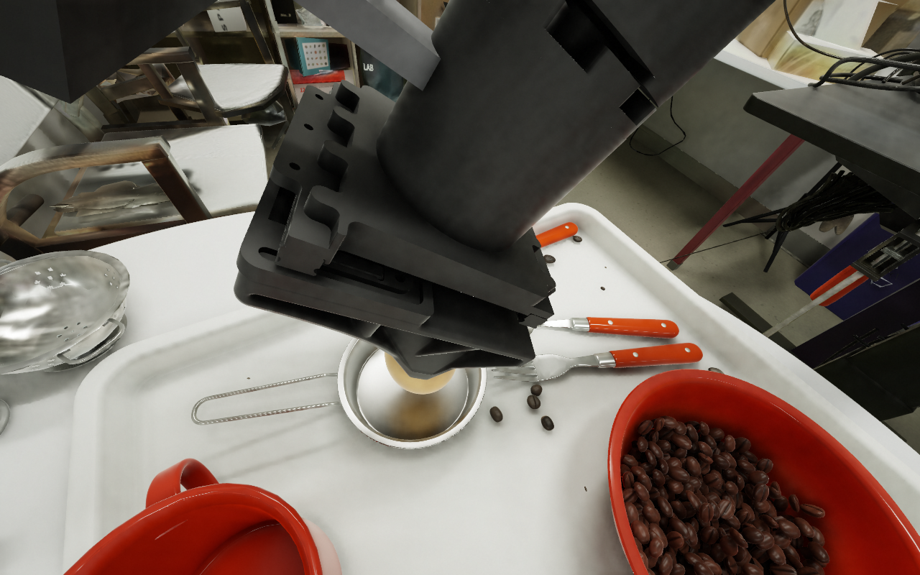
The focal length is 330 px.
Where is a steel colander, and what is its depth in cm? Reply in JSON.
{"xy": [21, 344], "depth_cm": 22.5}
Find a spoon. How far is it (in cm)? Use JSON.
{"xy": [646, 324], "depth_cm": 29.3}
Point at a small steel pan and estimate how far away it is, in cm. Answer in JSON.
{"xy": [428, 425], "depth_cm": 22.6}
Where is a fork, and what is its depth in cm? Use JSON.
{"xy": [545, 370], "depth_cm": 26.1}
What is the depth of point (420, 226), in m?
0.087
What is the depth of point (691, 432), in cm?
21.6
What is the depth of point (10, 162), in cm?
56.5
